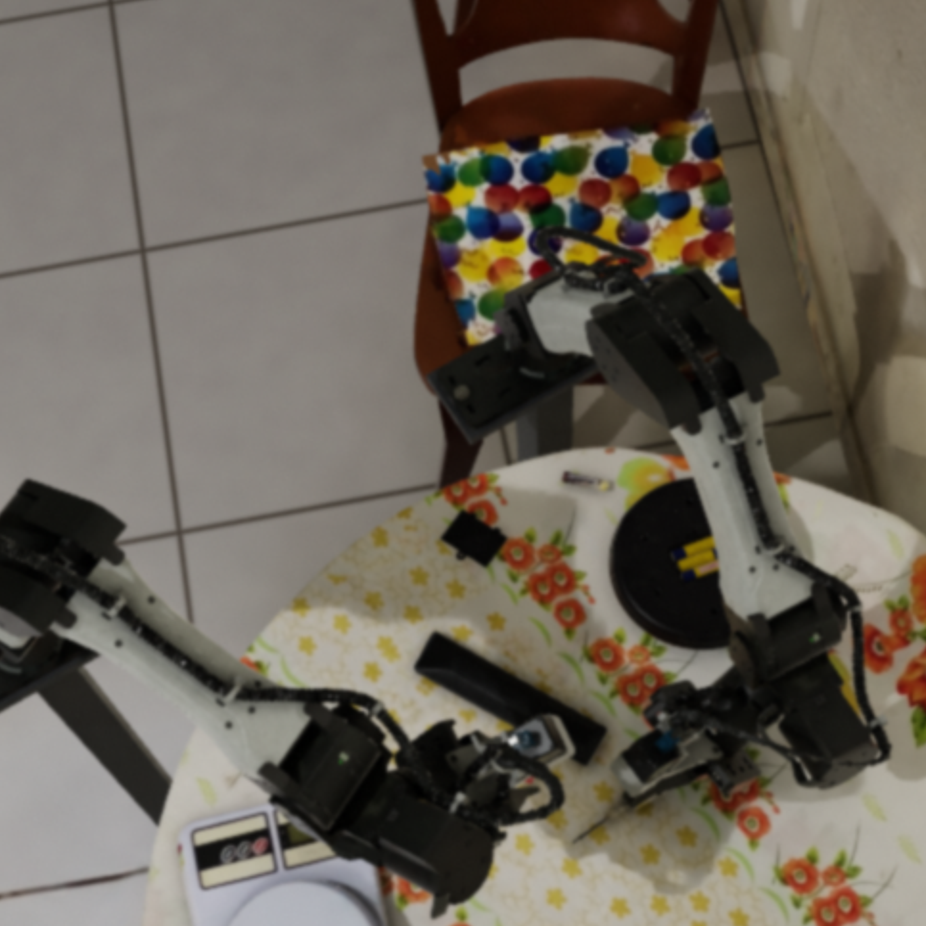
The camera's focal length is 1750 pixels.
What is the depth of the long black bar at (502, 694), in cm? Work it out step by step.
True span ≈ 17.7 cm
Endpoints: (423, 650), (598, 748)
Span in pixels = √((598 − 423)² + (748 − 650)²) = 201 px
Distance from the camera = focal length × true span ÷ span in pixels = 1750 × 17.7 ÷ 201 = 154.1 cm
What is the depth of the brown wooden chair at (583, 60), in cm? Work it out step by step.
True span ≈ 32.4 cm
Endpoints: (425, 60), (707, 60)
Span in pixels = 707 − 425 = 282 px
Distance from the camera = focal length × true span ÷ span in pixels = 1750 × 32.4 ÷ 282 = 201.1 cm
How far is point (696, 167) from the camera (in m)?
2.019
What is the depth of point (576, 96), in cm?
209.2
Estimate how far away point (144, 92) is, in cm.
262.1
